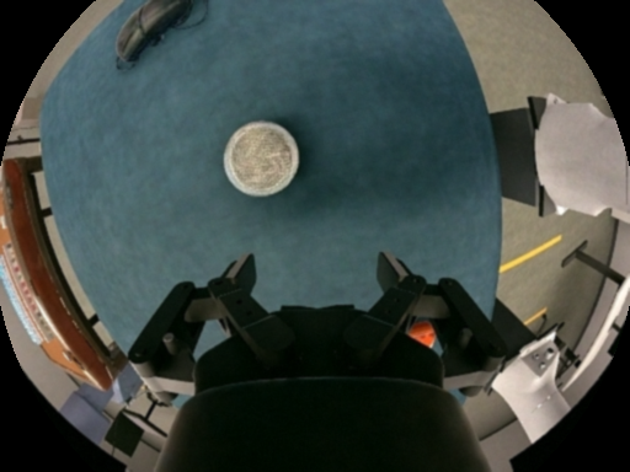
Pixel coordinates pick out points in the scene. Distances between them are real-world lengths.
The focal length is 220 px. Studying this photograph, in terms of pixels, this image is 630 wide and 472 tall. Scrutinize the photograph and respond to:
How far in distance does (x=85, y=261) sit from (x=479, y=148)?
60.1 cm

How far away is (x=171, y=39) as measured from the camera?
0.472ft

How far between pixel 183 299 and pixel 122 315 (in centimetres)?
35.1

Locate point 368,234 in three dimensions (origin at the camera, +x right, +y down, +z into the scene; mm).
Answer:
(53, -2, 217)

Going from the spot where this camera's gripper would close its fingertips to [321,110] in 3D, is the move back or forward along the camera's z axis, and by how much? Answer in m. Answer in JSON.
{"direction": "forward", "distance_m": 0.023}

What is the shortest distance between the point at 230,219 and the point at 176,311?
0.479 feet

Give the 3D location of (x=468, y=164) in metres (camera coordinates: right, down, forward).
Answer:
(0.164, -0.077, 0.190)

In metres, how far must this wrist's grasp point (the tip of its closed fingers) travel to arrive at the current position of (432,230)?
0.140

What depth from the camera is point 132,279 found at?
0.797 feet

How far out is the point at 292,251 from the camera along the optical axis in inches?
8.80

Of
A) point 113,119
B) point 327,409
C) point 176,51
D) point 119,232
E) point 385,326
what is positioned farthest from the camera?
point 119,232

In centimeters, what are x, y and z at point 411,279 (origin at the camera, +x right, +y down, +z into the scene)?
(4.9, 2.2, 10.4)

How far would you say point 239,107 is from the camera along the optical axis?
17.8cm

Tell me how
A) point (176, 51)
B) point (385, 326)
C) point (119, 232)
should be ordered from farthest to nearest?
point (119, 232) > point (176, 51) > point (385, 326)

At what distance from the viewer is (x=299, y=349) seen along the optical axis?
0.064 metres

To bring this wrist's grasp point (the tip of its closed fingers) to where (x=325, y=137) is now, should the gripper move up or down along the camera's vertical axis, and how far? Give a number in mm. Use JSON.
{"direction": "up", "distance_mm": 108}

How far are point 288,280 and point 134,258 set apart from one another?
217 mm

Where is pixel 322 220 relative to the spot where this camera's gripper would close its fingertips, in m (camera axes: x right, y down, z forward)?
(0.007, -0.033, 0.057)

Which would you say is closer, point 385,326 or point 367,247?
point 385,326

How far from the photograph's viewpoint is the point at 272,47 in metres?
0.157

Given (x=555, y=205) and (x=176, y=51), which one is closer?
(x=176, y=51)

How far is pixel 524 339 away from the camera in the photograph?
32.5 centimetres

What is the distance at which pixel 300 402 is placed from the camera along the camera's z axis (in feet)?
0.080

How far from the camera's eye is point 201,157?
19.3 cm

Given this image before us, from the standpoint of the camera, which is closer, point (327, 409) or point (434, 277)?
point (327, 409)

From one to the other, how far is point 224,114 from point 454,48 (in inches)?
10.19

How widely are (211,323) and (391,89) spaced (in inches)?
13.60
